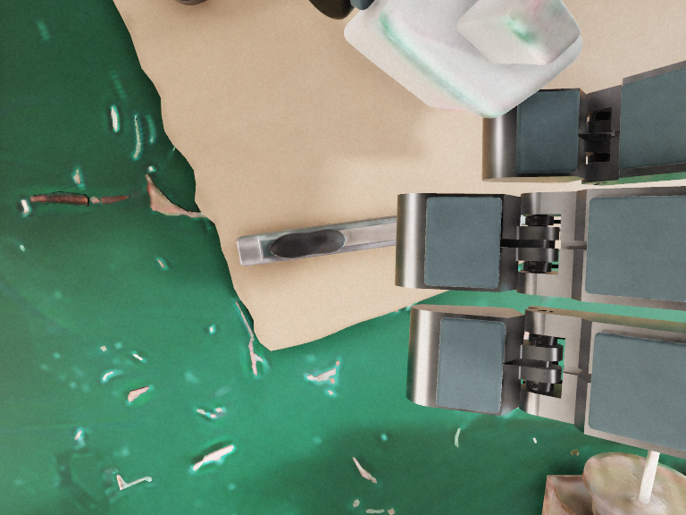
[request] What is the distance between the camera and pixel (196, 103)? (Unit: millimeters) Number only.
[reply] 174
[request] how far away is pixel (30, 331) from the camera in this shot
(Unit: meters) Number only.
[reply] 0.198
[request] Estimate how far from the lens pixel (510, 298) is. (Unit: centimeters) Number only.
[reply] 22.3
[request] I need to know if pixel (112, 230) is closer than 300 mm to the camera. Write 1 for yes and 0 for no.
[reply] 1
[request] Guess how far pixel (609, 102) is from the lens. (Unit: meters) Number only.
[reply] 0.131
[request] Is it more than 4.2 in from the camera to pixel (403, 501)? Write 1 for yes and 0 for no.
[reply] 1
